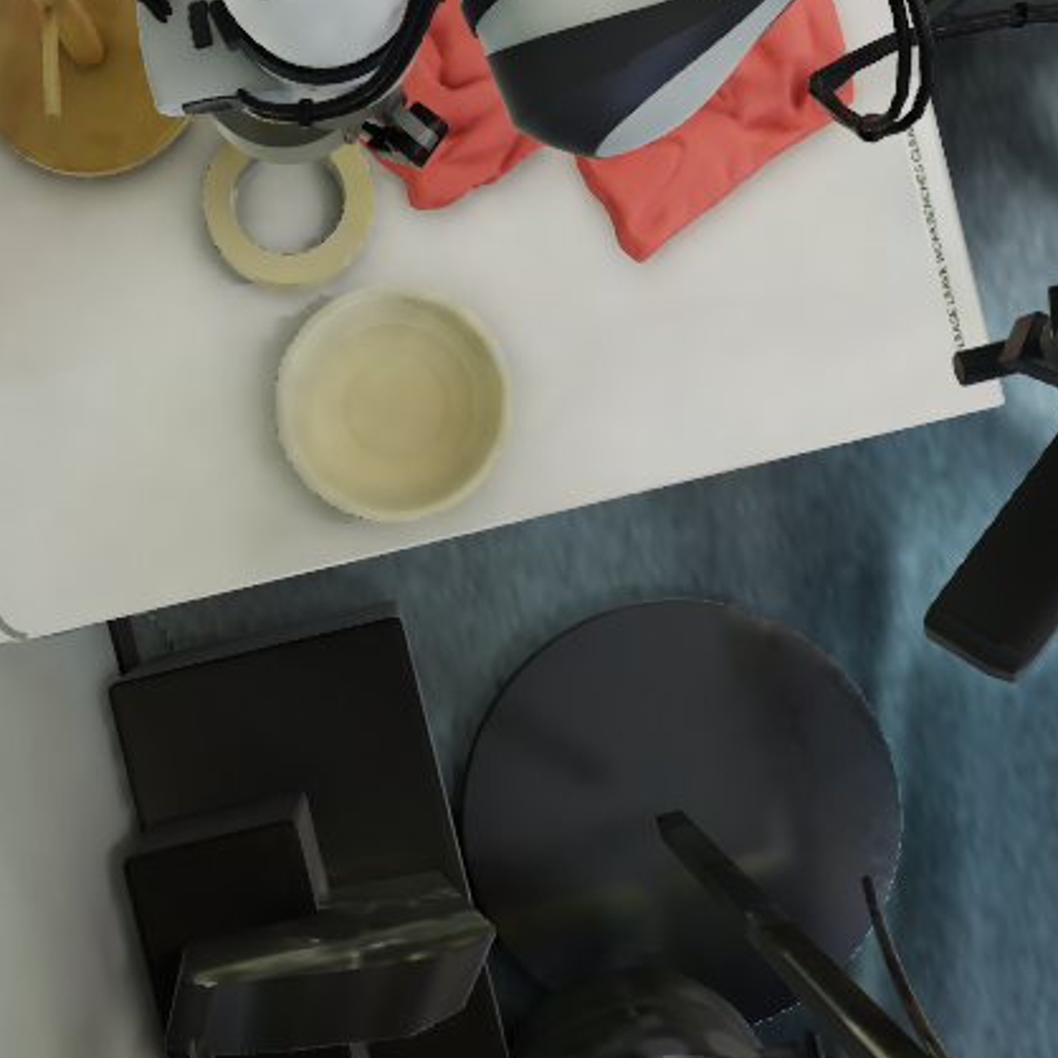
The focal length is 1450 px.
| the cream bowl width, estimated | 154 mm |
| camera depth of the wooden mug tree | 982 mm |
